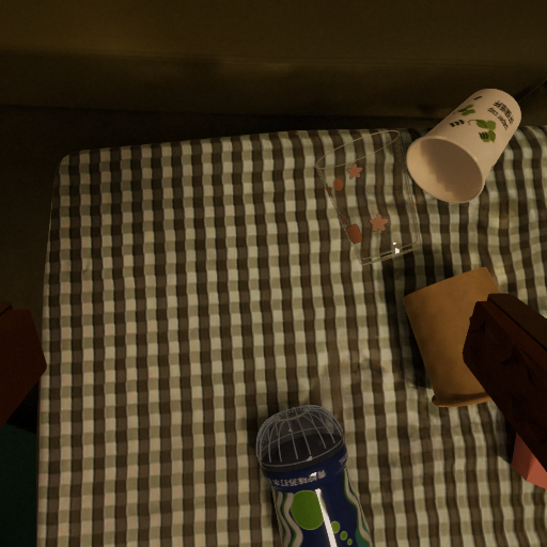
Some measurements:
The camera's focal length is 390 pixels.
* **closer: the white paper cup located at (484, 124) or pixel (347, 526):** Pixel (347, 526).
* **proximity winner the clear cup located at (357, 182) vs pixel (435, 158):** The clear cup located at (357, 182).
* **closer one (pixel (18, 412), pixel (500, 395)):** Pixel (500, 395).
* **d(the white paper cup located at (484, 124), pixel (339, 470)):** 29.8 cm.
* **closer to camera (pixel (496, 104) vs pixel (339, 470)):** Pixel (339, 470).
